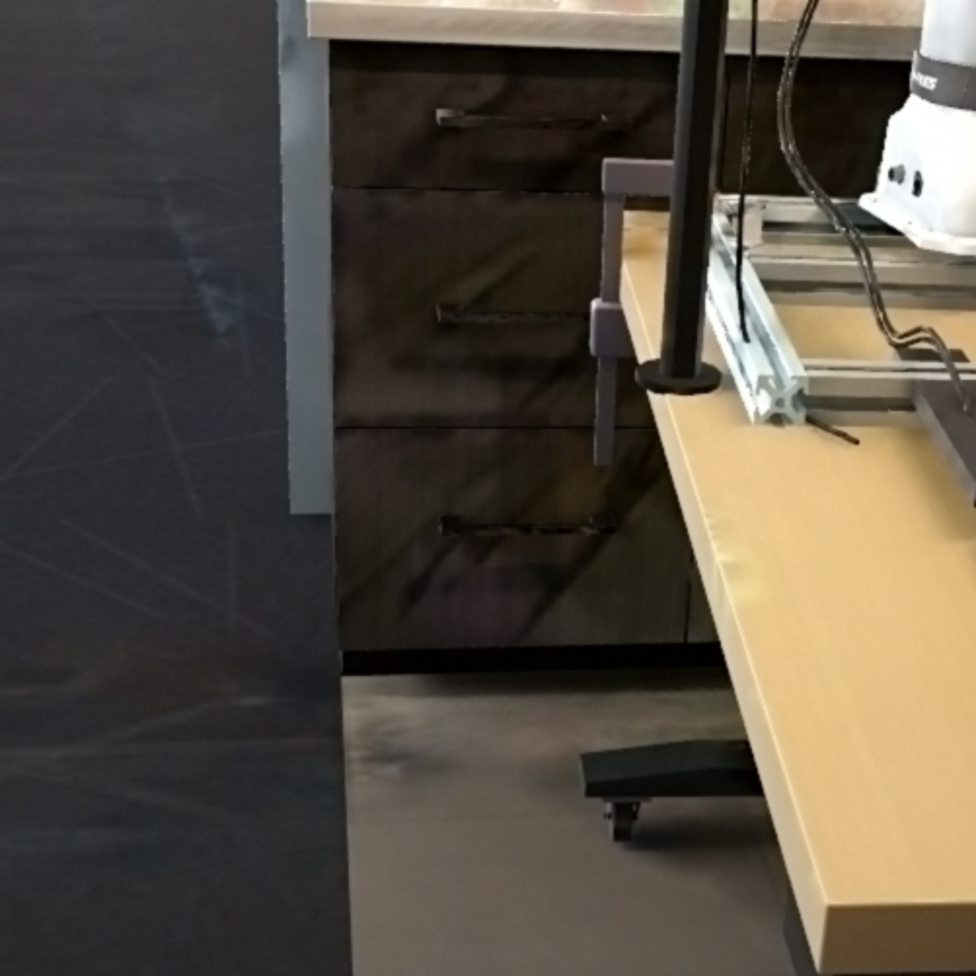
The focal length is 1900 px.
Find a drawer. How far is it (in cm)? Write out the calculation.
Position in the image: (439, 115)
Edges: (500, 188), (505, 48)
Span in the image = √((505 − 500)² + (188 − 48)²) = 140 px
Actual span ≈ 15.2 cm
Distance = focal length × actual span ÷ span in the image = 1900 × 15.2 ÷ 140 = 206.3 cm
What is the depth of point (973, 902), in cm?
86.2
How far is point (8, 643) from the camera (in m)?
2.461
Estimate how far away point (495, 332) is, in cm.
218.6
